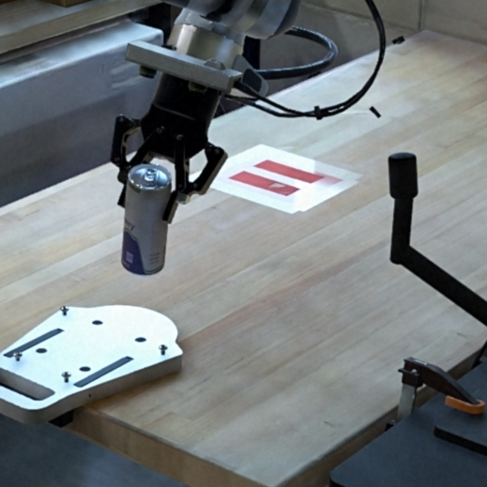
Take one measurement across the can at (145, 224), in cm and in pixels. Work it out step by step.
True size ≈ 14.0 cm
Edges: (141, 276), (151, 163)
Size in pixels = √((151 − 141)² + (276 − 163)²) = 113 px
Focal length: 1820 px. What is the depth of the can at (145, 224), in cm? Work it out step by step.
Distance from the camera = focal length × true size / size in pixels = 1820 × 14.0 / 113 = 225.5 cm
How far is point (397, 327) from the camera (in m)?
2.307
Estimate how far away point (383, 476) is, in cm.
193.2
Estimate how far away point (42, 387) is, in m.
2.089
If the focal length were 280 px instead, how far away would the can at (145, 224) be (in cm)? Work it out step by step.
Distance from the camera = focal length × true size / size in pixels = 280 × 14.0 / 113 = 34.7 cm
